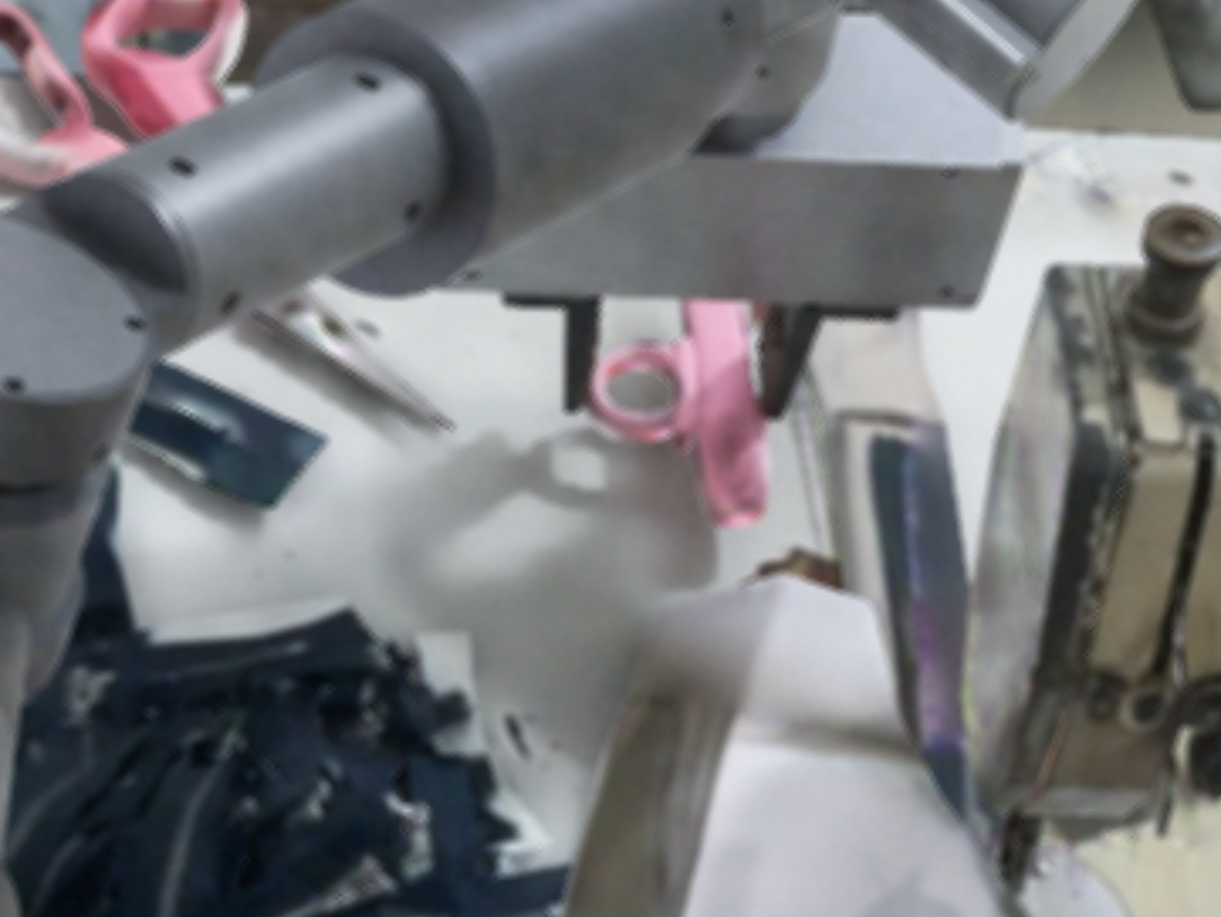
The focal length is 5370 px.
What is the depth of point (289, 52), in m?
1.068
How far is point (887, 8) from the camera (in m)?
1.244
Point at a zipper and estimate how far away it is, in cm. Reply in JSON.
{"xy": [197, 438], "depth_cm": 152.2}
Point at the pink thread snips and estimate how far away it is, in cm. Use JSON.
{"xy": [701, 428], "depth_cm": 152.2}
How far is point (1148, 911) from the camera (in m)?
1.457
